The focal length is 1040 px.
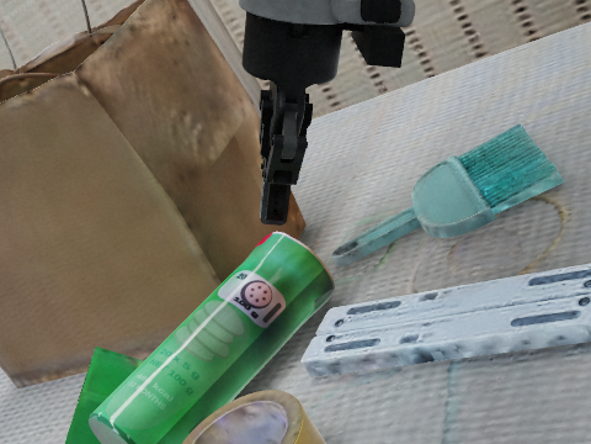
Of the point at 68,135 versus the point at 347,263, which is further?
the point at 347,263

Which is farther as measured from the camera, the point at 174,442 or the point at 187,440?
the point at 174,442

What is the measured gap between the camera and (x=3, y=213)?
885mm

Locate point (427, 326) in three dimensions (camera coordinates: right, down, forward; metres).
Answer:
(0.091, 0.071, 0.714)

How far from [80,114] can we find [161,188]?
0.084 meters

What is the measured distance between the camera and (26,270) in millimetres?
909

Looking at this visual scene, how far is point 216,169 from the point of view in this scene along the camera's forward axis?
2.816 feet

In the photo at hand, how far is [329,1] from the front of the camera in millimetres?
755

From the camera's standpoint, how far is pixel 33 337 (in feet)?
3.140

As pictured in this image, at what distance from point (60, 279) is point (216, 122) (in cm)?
19.2

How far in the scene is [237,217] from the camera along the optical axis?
34.44 inches

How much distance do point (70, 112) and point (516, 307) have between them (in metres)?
0.366

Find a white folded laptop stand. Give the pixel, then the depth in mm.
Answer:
[579,307], 647 mm

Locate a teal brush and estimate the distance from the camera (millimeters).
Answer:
[467, 194], 852 millimeters

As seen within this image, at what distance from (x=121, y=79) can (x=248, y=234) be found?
0.569 feet

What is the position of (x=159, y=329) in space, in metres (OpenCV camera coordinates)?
(-0.117, 0.093, 0.897)

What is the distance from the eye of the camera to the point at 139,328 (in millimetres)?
904

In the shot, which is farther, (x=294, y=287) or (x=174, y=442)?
(x=294, y=287)

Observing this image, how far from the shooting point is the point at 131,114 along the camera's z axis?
0.804 m

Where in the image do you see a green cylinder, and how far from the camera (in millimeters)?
(219, 329), 766 millimeters
